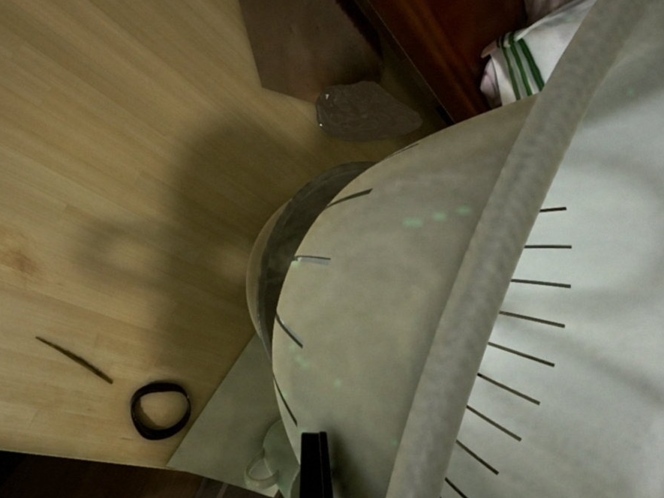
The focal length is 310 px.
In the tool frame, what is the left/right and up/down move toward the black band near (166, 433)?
The in-plane displacement from the gripper axis to the black band near (166, 433) amounts to 176 mm to the left and 180 mm down.

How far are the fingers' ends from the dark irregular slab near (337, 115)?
It measures 422 mm.

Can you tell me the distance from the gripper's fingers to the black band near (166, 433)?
Something like 348 mm.

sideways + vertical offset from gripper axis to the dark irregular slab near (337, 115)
You'd move 27 mm to the right and 199 mm up.

